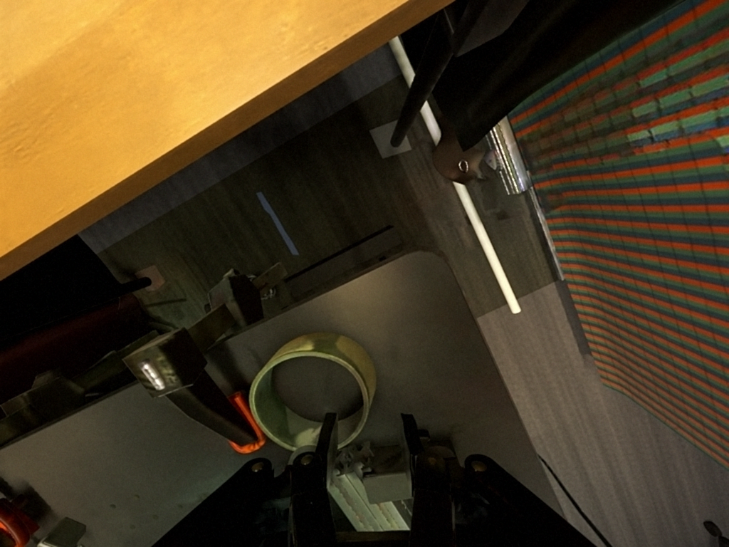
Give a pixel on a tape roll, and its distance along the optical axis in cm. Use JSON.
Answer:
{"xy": [285, 430], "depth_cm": 20.4}

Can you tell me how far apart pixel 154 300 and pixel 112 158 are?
3.824 feet

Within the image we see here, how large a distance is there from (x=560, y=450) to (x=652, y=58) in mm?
1478

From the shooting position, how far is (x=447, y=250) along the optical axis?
1.036 meters

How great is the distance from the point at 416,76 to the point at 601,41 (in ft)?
0.860

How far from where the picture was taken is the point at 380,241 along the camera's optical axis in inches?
36.62

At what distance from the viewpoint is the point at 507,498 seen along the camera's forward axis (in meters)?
0.096

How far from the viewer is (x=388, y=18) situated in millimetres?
144

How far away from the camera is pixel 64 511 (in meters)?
0.243

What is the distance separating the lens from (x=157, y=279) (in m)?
1.064

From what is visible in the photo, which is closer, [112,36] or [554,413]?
[112,36]

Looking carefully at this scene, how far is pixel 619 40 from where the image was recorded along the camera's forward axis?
445mm

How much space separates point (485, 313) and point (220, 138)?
1.111m

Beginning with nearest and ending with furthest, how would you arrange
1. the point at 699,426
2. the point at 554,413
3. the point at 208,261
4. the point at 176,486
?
the point at 176,486
the point at 699,426
the point at 208,261
the point at 554,413

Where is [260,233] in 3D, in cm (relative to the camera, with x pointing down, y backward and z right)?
(-14.9, -102.2, -38.7)

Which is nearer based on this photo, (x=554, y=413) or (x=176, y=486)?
(x=176, y=486)

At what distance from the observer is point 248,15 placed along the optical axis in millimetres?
141

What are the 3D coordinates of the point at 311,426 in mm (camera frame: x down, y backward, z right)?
(119, -215, -41)
